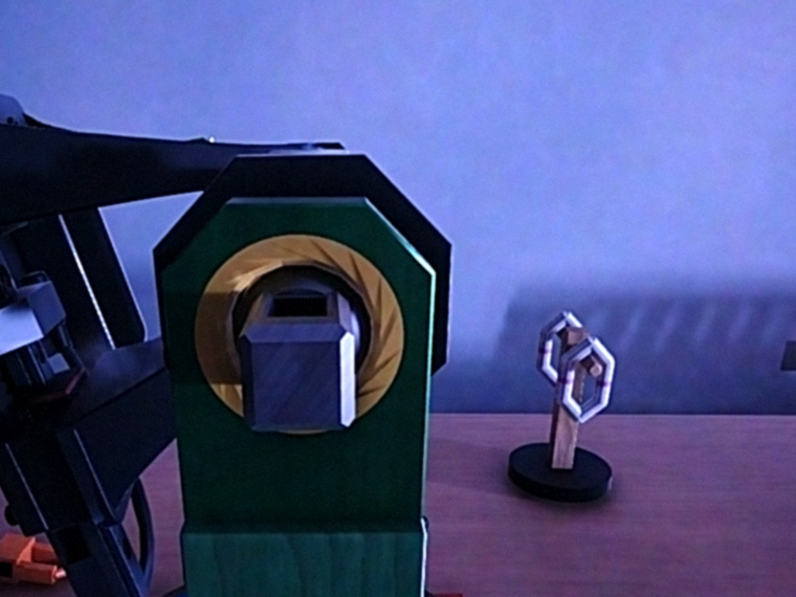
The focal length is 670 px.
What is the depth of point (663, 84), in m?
1.675
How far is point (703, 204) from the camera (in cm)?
176.8
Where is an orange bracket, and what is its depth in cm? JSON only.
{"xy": [9, 552], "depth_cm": 31.7}
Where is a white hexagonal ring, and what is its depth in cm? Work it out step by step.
Location: (564, 389)
Edges: (577, 421), (591, 337)
Size in the image = √((591 − 577)² + (421 − 337)²) = 85 px
True size ≈ 4.7 cm
Distance = focal length × true size ÷ size in the image = 670 × 4.7 ÷ 85 = 37.0 cm
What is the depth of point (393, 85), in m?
1.695
